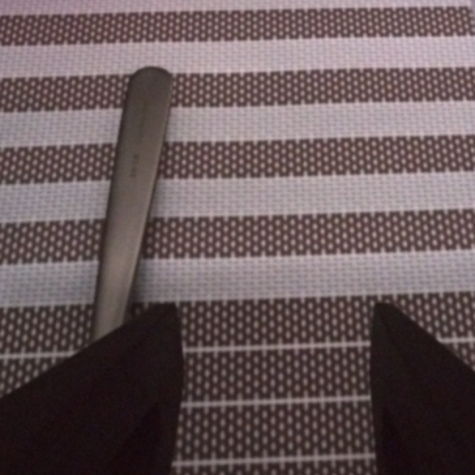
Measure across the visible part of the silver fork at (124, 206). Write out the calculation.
Actual size ≈ 1.2 cm
Edges: (107, 203), (151, 211)
Size in the image = √((151 - 107)² + (211 - 203)²) = 45 px
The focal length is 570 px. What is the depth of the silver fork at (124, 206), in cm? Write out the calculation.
Distance = focal length · actual size / size in the image = 570 · 1.2 / 45 = 15.2 cm
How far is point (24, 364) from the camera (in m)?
0.14
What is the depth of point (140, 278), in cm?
14.6
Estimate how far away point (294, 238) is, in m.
0.15
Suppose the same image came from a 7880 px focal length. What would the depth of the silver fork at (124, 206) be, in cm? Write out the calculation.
Distance = focal length · actual size / size in the image = 7880 · 1.2 / 45 = 210.1 cm
